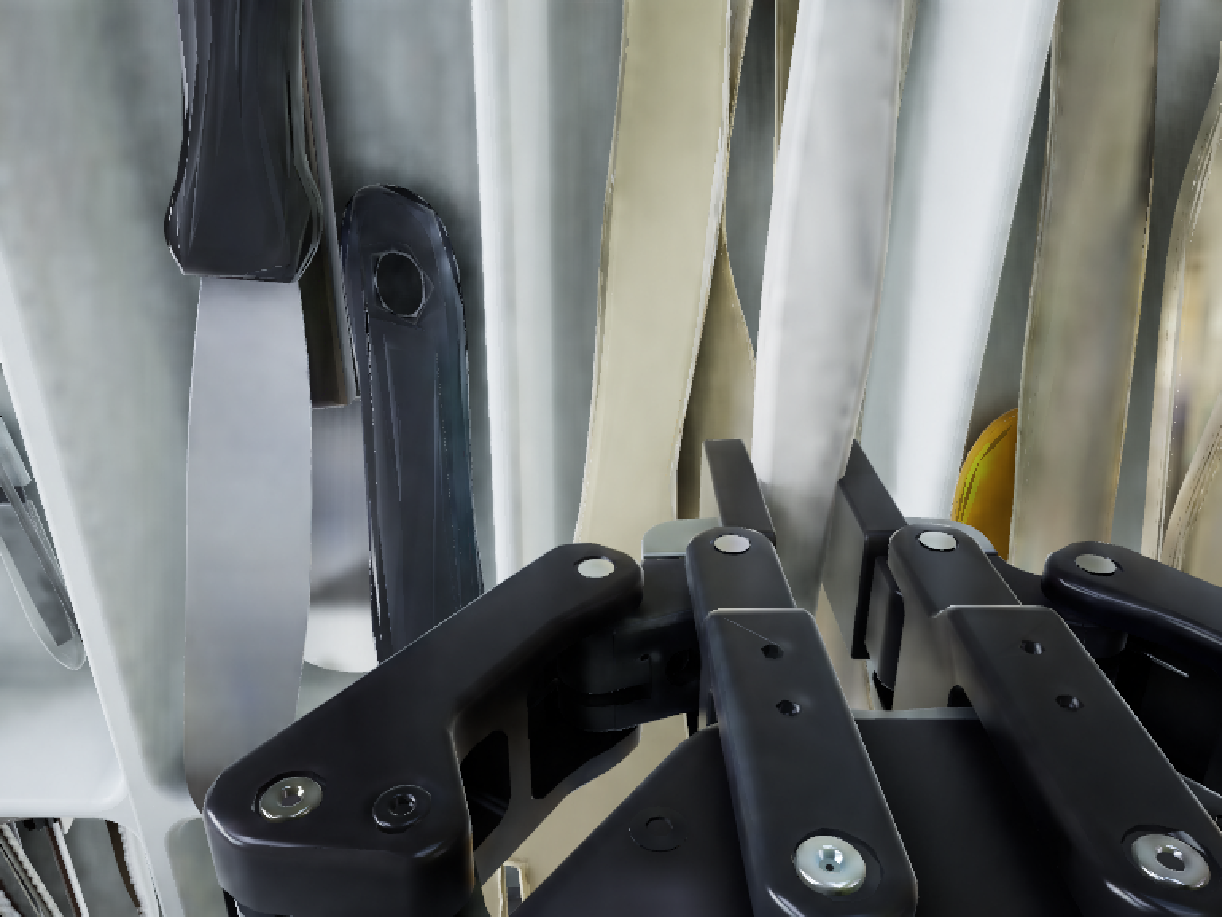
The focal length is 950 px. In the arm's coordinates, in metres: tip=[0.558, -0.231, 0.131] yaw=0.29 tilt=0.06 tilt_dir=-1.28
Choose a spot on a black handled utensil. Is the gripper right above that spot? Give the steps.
Black handled utensil: pixel (250, 183)
Where the gripper would land: (749, 412)
Gap right in the image: about -0.097 m
Gap up in the image: about 0.048 m
Image right, in the arm's axes = (cos(yaw), sin(yaw)) = (cos(0.29), sin(0.29)) = (0.958, 0.286)
Image up, in the arm's axes = (-sin(yaw), cos(yaw)) = (-0.286, 0.958)
Move = gap right * image right + gap up * image up = -0.097 * (0.958, 0.286) + 0.048 * (-0.286, 0.958) = (-0.107, 0.018) m
Goal = tip + move = (0.558, -0.231) + (-0.107, 0.018) = (0.451, -0.213) m
Length of the move = sqrt((-0.107)^2 + 0.018^2) = 0.109 m
Lined up (within 0.02 m)? 0.109 >= 0.02, so no
